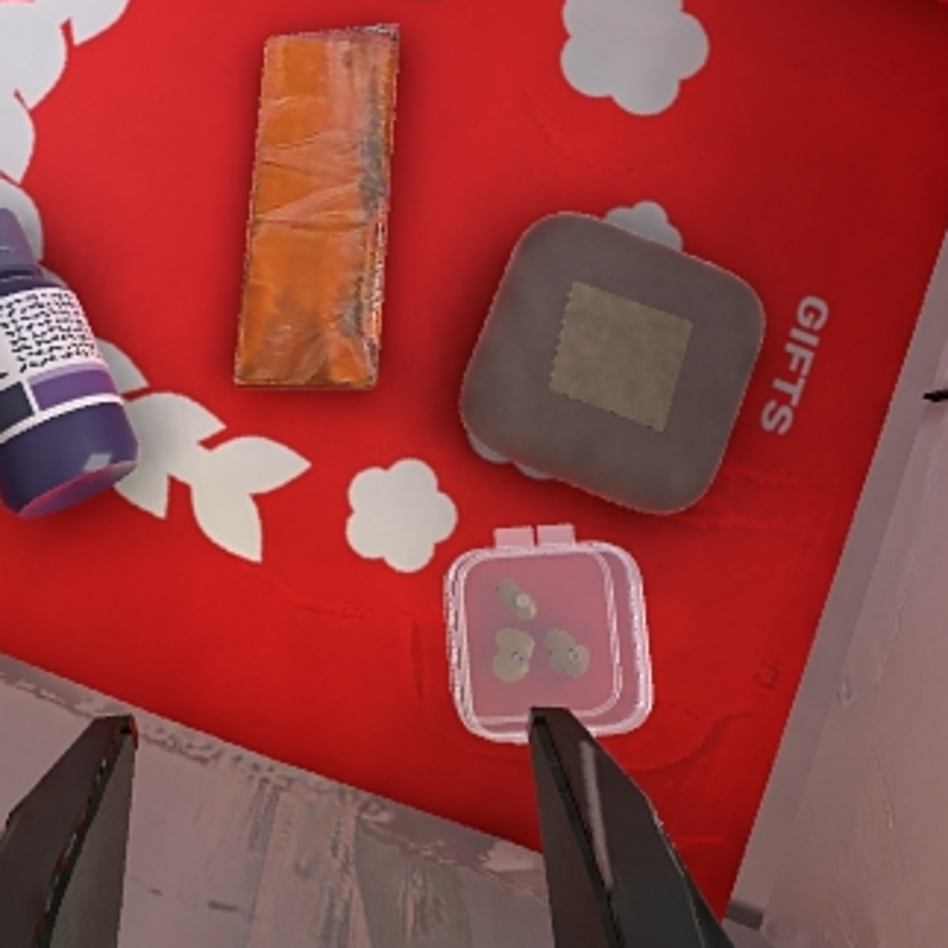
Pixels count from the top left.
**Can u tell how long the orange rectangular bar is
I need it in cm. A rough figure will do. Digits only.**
8

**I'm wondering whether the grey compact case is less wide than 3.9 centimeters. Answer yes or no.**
No

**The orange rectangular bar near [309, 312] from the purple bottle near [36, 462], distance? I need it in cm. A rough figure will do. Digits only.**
6

